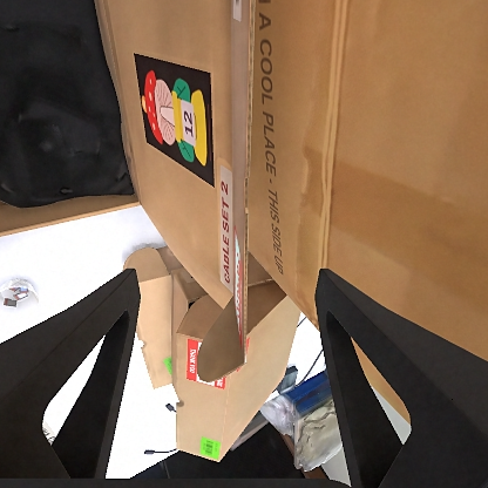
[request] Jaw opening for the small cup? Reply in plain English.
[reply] The true width of the small cup is 63 millimetres.
